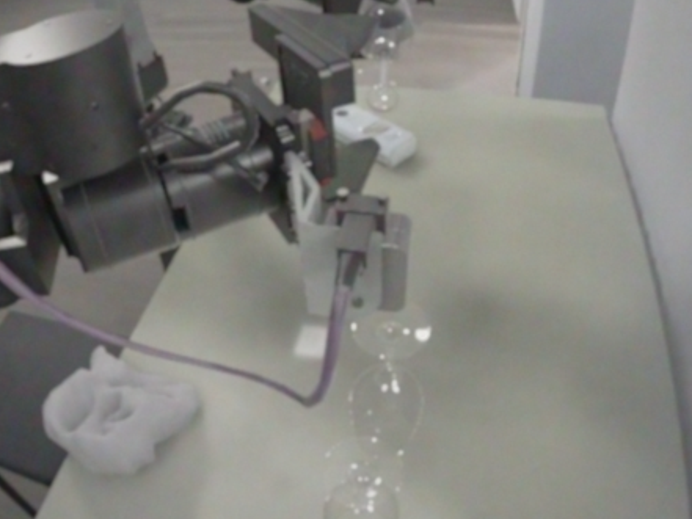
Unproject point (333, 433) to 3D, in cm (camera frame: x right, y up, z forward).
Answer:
(-1.0, -16.1, 53.0)

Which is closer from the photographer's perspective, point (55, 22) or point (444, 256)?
point (55, 22)

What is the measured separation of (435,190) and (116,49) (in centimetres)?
60.9

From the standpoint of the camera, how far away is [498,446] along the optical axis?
1.685 ft

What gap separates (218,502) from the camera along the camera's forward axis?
0.48m

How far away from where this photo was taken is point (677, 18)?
61.3 centimetres

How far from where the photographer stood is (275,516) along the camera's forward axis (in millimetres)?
470

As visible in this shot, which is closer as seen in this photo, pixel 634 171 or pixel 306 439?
pixel 306 439

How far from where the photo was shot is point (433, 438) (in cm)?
52.3

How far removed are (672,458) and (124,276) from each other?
5.204ft

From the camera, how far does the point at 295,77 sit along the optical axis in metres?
0.27

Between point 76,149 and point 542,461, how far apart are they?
461 millimetres

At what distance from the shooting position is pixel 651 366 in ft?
1.85

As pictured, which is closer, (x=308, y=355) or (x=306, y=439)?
(x=306, y=439)

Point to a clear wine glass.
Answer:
[352, 518]

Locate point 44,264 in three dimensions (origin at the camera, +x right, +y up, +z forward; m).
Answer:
(-0.147, -0.005, 0.263)

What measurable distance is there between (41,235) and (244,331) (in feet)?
1.21

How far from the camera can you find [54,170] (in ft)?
0.76

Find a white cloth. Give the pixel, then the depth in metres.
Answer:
[124, 408], 0.474 metres
